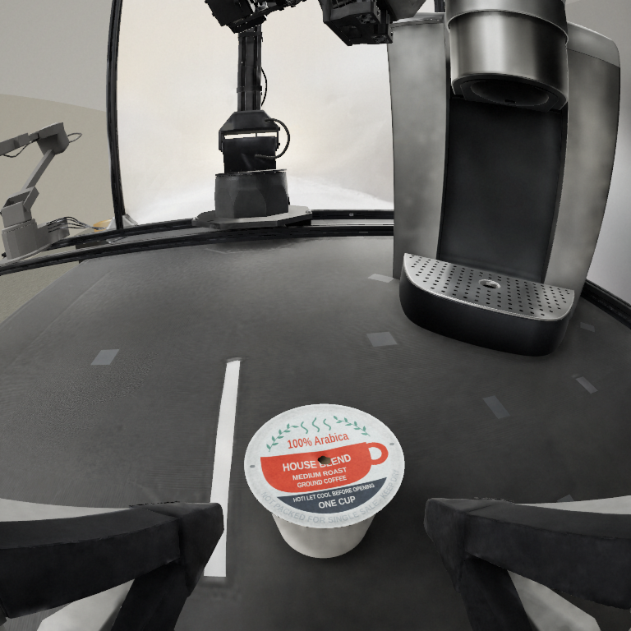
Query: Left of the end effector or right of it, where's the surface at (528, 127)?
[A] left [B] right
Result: [B]
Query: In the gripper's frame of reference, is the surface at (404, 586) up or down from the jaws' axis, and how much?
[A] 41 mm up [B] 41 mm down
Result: [B]
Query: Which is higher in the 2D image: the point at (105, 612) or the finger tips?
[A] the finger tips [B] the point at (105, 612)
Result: [A]
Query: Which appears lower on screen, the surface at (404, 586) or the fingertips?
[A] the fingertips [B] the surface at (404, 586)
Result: [B]
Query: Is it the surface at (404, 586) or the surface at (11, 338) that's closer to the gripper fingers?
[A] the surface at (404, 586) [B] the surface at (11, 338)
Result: [A]
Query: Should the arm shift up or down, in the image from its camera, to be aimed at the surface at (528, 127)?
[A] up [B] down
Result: [A]
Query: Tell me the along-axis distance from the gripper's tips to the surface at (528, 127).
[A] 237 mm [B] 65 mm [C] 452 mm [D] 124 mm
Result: [D]
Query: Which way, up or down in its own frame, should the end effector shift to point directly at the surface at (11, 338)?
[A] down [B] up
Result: [B]
